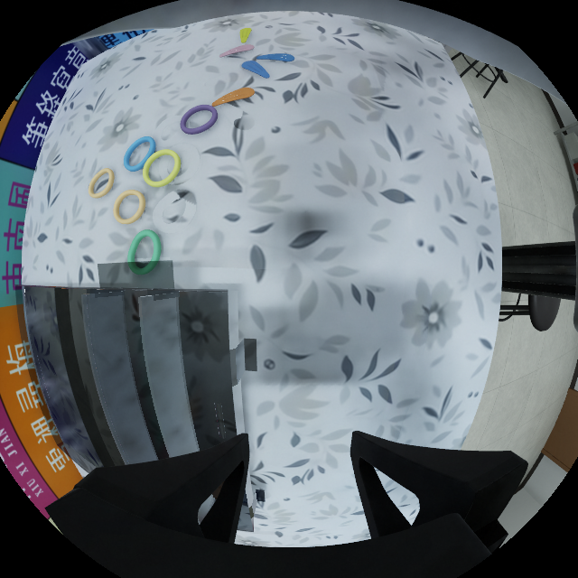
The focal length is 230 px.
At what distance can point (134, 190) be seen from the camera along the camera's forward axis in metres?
0.18

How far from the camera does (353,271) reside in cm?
19.1

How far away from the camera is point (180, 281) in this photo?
0.627 feet

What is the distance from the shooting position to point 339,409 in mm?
201

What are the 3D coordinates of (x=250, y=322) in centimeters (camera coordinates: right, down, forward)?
(-3.3, 2.9, 19.4)

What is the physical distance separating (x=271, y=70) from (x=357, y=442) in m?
0.33

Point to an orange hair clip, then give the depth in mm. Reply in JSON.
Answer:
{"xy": [232, 95], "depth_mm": 173}

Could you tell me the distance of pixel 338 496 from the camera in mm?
213

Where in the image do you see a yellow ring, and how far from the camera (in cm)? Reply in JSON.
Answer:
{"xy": [148, 162], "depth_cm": 17.5}

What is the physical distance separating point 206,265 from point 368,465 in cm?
18.4

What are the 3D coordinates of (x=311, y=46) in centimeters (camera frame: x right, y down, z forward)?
(2.7, -30.1, 17.0)

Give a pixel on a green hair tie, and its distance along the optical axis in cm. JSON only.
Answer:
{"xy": [130, 256], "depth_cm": 18.1}

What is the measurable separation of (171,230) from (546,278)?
0.59 metres

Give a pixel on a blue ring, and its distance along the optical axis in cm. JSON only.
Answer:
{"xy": [127, 154], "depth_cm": 17.4}

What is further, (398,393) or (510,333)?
(510,333)

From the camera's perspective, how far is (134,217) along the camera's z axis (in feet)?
0.59

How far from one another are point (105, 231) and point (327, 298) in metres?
0.24

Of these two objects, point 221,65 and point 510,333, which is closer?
point 221,65

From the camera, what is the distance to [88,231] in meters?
0.19

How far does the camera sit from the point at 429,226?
189 millimetres

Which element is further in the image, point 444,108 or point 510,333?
point 510,333

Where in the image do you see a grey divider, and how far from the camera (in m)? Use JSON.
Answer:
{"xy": [157, 332], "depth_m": 0.152}
